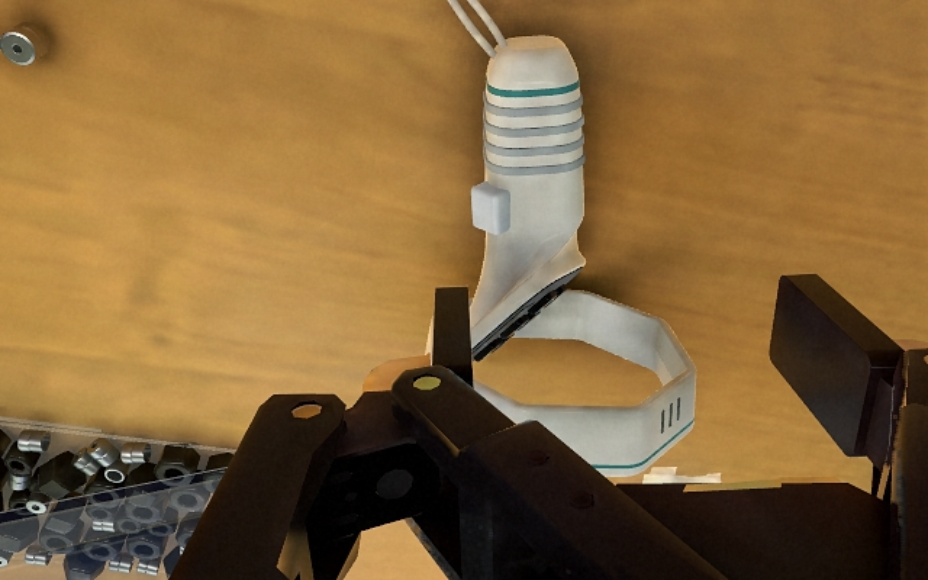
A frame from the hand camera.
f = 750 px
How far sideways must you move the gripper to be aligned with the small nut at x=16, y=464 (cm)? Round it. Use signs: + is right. -23
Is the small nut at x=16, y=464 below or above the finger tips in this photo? Below
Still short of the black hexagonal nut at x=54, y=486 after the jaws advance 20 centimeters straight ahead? No
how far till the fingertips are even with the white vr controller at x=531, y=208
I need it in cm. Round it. 7
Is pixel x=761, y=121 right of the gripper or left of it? right
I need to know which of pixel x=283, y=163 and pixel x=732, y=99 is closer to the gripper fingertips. pixel x=732, y=99
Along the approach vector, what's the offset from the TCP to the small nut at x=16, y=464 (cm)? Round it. 12
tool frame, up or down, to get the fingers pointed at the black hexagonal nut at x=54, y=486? down
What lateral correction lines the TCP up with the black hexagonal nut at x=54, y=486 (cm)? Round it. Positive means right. -21
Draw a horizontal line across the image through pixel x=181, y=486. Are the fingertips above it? Yes
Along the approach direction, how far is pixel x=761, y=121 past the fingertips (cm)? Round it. 10
